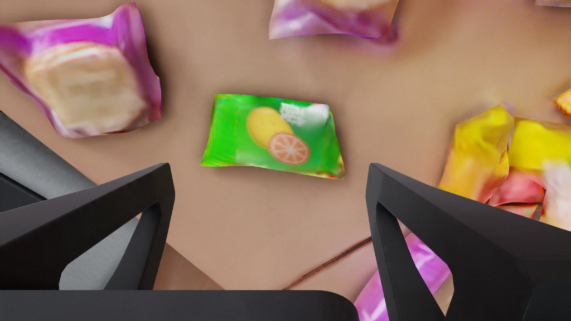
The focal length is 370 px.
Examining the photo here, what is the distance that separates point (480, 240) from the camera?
0.190 feet

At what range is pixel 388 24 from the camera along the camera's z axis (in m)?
0.146

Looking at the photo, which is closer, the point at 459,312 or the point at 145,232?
the point at 459,312

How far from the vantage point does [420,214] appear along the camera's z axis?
80 millimetres

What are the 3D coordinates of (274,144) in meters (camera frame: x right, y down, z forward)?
(-0.005, -0.007, 0.160)

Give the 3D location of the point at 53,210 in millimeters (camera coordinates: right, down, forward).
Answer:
(-45, 10, 71)

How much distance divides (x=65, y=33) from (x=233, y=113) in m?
0.070

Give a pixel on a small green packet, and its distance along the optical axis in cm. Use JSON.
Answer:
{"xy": [292, 129], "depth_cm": 15.8}

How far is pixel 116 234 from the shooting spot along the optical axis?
1.824 ft

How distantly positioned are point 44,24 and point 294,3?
97 mm

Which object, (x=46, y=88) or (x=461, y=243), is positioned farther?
(x=46, y=88)

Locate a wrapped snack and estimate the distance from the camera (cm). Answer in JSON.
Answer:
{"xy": [63, 72], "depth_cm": 13.9}

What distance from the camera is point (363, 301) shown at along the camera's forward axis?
0.228 metres

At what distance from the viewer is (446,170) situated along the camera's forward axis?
18.8 centimetres

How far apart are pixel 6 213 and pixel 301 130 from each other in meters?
0.111

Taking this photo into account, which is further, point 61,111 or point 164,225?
point 61,111

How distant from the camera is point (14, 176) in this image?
0.508 metres

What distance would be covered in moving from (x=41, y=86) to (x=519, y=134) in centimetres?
21.5
